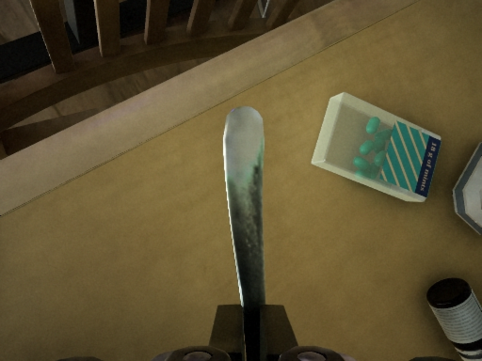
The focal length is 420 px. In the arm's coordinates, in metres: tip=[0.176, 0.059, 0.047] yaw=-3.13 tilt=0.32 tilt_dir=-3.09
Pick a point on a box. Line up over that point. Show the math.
Box: pixel (398, 170)
Where the gripper would land: (179, 271)
Gap right in the image ≈ 0.126 m
Gap up in the image ≈ 0.054 m
Image right, in the arm's axes = (cos(yaw), sin(yaw)) = (cos(-3.13), sin(-3.13)) = (-1.000, -0.012)
Image up, in the arm's axes = (-sin(yaw), cos(yaw)) = (0.012, -1.000)
Move = gap right × image right + gap up × image up = 0.126 × (-1.000, -0.012) + 0.054 × (0.012, -1.000) = (-0.125, -0.056) m
New position = tip + move = (0.176, 0.059) + (-0.125, -0.056) = (0.051, 0.003) m
Length of the move = √((-0.125)² + (-0.056)²) = 0.137 m
Lined up before moving (within 0.02 m)? 0.137 ≥ 0.02, so no
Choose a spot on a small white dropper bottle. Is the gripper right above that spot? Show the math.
Small white dropper bottle: pixel (462, 329)
Where the gripper would land: (179, 271)
Gap right in the image ≈ 0.165 m
Gap up in the image ≈ -0.040 m
Image right, in the arm's axes = (cos(yaw), sin(yaw)) = (cos(-3.13), sin(-3.13)) = (-1.000, -0.012)
Image up, in the arm's axes = (-sin(yaw), cos(yaw)) = (0.012, -1.000)
Move = gap right × image right + gap up × image up = 0.165 × (-1.000, -0.012) + (-0.040) × (0.012, -1.000) = (-0.165, 0.038) m
New position = tip + move = (0.176, 0.059) + (-0.165, 0.038) = (0.011, 0.097) m
Length of the move = √((-0.165)² + 0.038²) = 0.169 m
Lined up (within 0.02 m)? 0.169 ≥ 0.02, so no
